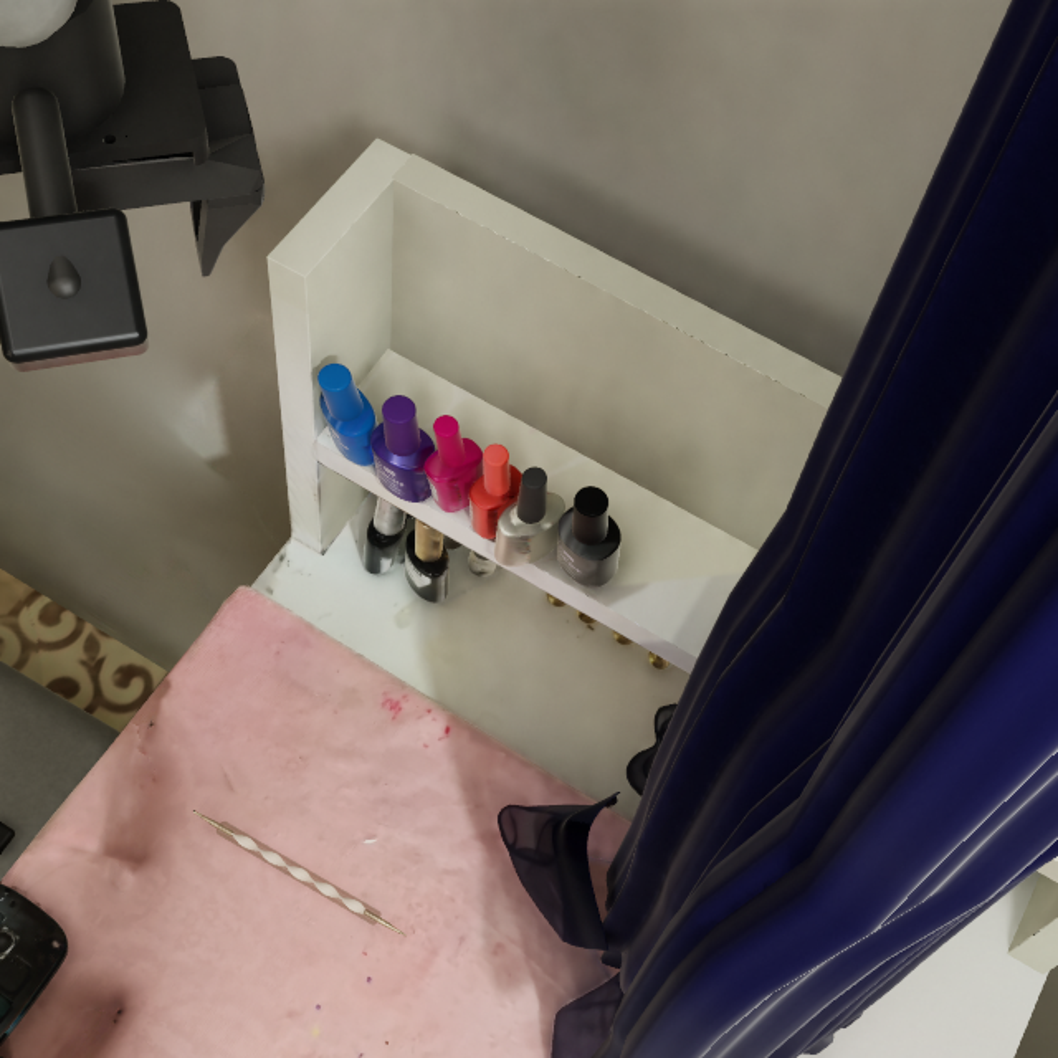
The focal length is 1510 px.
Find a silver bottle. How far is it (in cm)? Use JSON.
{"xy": [523, 539], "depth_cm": 72.2}
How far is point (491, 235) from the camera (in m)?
0.69
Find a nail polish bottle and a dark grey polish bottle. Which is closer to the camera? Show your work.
Nail polish bottle: pixel (374, 549), depth ≈ 85.0 cm
Dark grey polish bottle: pixel (600, 559), depth ≈ 71.3 cm
Comparison: 71.3 < 85.0
Closer: dark grey polish bottle
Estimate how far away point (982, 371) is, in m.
0.31
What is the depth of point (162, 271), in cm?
100.7
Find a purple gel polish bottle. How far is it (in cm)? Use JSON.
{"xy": [404, 470], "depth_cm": 73.0}
